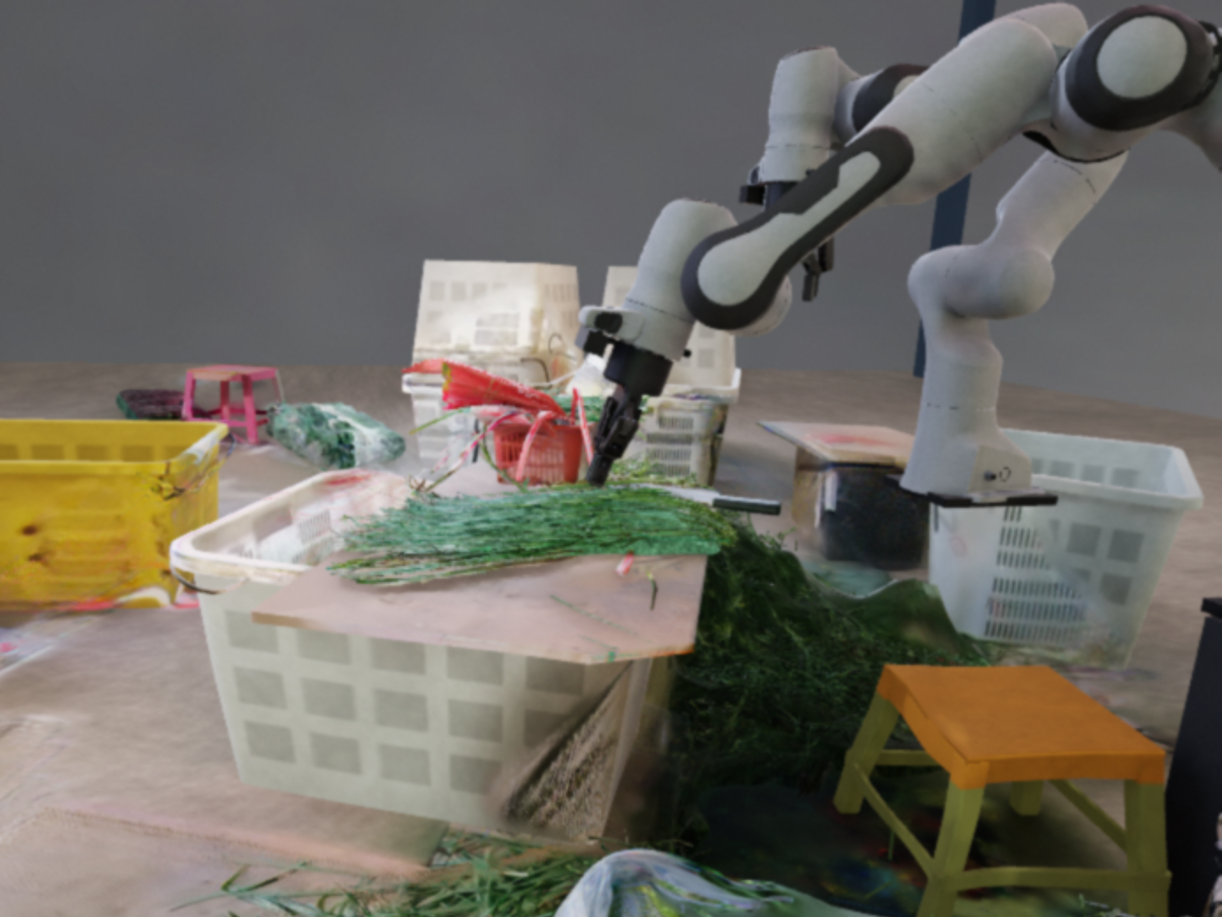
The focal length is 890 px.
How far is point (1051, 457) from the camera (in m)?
2.178
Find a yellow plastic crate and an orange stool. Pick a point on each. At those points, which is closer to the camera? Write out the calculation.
Yellow plastic crate: at (111, 489), depth ~ 172.8 cm
Orange stool: at (1050, 715), depth ~ 102.1 cm
Compare the depths: 102.1 < 172.8
Closer: orange stool
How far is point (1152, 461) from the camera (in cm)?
207.1
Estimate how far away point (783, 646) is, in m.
1.627
